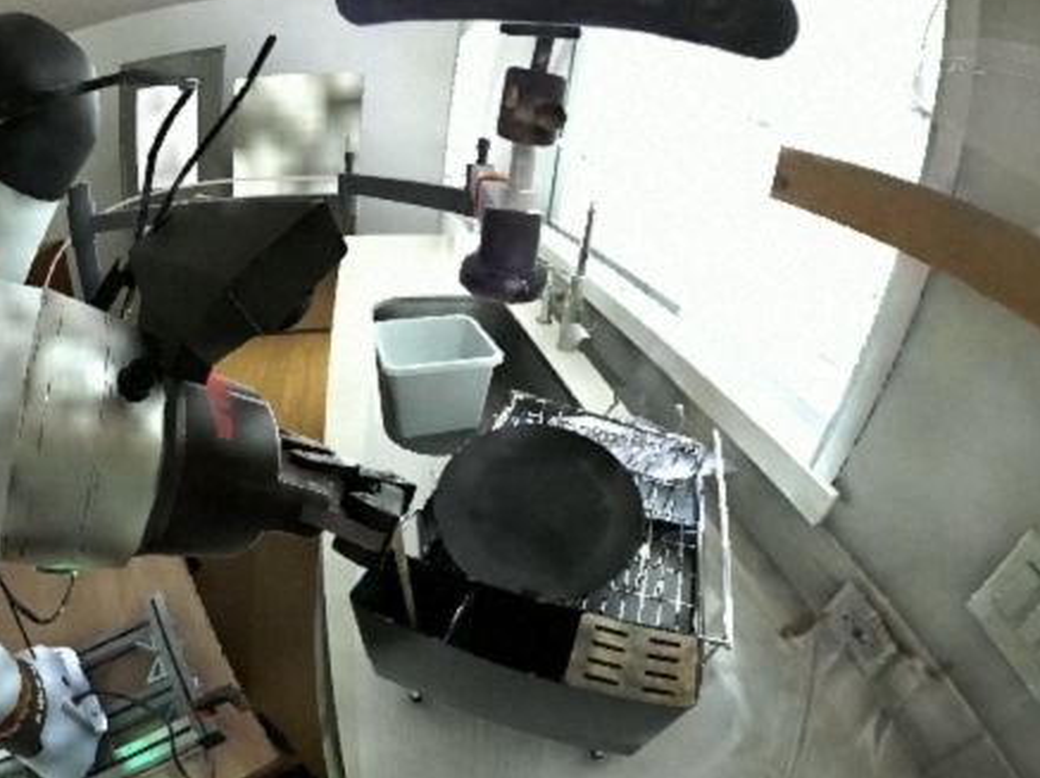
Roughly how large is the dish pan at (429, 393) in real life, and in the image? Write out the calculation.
True size ≈ 26.7 cm
Edges: (383, 381), (497, 364)
Size in the image = √((497 − 383)² + (381 − 364)²) = 115 px
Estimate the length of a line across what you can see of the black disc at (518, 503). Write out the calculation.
True size ≈ 22.7 cm
Edges: (437, 481), (642, 539)
Size in the image = √((642 − 437)² + (539 − 481)²) = 213 px
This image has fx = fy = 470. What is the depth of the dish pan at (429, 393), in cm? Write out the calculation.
Distance = focal length × true size ÷ size in the image = 470 × 26.7 ÷ 115 = 109.1 cm
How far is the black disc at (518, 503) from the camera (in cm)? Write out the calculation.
Distance = focal length × true size ÷ size in the image = 470 × 22.7 ÷ 213 = 50.1 cm
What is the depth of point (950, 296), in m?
0.37
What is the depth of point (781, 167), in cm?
25.2
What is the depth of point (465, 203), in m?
0.41
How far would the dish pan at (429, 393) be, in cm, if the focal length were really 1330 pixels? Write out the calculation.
Distance = focal length × true size ÷ size in the image = 1330 × 26.7 ÷ 115 = 308.8 cm
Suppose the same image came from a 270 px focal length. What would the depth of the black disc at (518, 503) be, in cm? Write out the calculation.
Distance = focal length × true size ÷ size in the image = 270 × 22.7 ÷ 213 = 28.8 cm
